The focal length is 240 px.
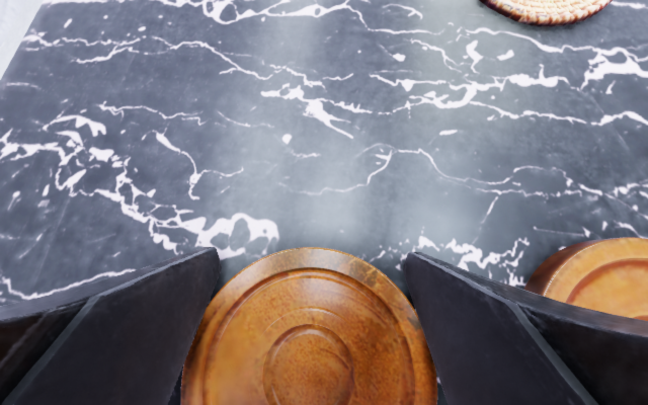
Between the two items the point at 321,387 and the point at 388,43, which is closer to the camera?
the point at 321,387

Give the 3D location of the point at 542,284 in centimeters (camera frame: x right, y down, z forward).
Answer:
(10.2, 3.8, 11.4)

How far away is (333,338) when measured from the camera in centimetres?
11.2

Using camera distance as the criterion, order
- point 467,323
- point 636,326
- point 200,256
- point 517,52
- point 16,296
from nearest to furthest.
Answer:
point 636,326, point 467,323, point 200,256, point 16,296, point 517,52

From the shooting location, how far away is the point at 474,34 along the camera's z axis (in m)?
0.16

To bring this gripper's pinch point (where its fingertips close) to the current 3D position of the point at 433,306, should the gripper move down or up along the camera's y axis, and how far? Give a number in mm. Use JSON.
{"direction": "down", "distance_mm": 18}

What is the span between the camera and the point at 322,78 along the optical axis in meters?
0.16

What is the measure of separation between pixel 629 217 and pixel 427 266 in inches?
5.05

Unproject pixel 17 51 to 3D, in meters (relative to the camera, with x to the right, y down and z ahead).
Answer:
(-0.209, -0.103, 0.166)

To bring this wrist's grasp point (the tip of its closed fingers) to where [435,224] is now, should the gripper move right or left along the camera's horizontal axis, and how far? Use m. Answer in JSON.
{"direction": "right", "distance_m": 0.067}

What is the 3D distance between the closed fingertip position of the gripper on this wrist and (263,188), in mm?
46

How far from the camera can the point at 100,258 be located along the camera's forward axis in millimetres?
131

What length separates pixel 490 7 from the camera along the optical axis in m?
0.16

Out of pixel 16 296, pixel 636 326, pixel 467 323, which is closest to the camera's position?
pixel 636 326

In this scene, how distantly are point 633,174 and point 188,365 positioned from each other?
9.80 inches

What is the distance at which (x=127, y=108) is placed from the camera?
0.15 meters

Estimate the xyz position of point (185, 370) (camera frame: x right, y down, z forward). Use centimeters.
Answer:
(-6.0, 7.3, 10.6)

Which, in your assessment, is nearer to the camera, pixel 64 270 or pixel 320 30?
pixel 64 270

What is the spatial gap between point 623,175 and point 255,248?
8.17 inches

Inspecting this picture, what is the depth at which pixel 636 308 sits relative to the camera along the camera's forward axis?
0.363 feet

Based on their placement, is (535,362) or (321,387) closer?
(535,362)

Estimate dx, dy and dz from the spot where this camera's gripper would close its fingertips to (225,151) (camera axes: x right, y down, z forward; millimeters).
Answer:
(-53, -52, 29)

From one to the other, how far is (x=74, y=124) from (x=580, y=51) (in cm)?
32.3

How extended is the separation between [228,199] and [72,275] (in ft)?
0.29

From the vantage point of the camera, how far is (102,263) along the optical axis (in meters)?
0.13

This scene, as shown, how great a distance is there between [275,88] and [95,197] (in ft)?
0.40

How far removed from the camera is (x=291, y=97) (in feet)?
0.50
